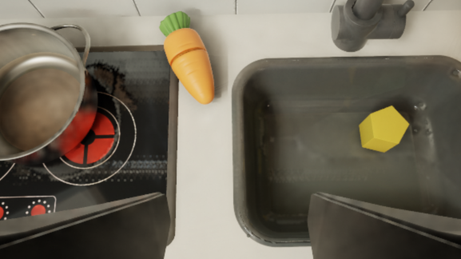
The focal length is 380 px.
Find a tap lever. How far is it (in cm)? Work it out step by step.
Pixel: (399, 30)
Edge pixels: (399, 37), (402, 4)
Size in the image = √((402 − 399)² + (37 − 4)²) = 33 px
Actual size ≈ 3.2 cm
Distance from the camera = focal length × actual size / size in the image = 380 × 3.2 / 33 = 36.8 cm
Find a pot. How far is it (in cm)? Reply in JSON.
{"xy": [47, 96], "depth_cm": 36.5}
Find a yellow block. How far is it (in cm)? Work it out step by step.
Pixel: (379, 129)
Edge pixels: (365, 147), (399, 113)
Size in the image = √((399 − 365)² + (147 − 113)²) = 48 px
Actual size ≈ 5.1 cm
Distance from the camera = focal length × actual size / size in the image = 380 × 5.1 / 48 = 40.4 cm
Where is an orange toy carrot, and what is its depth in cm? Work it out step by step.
Pixel: (199, 78)
Edge pixels: (187, 52), (200, 103)
Size in the image = √((200 − 187)² + (103 − 52)²) = 53 px
Actual size ≈ 4.8 cm
Distance from the camera = focal length × actual size / size in the image = 380 × 4.8 / 53 = 34.4 cm
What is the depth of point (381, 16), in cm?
34.1
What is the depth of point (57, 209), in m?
0.338
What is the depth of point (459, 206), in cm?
37.3
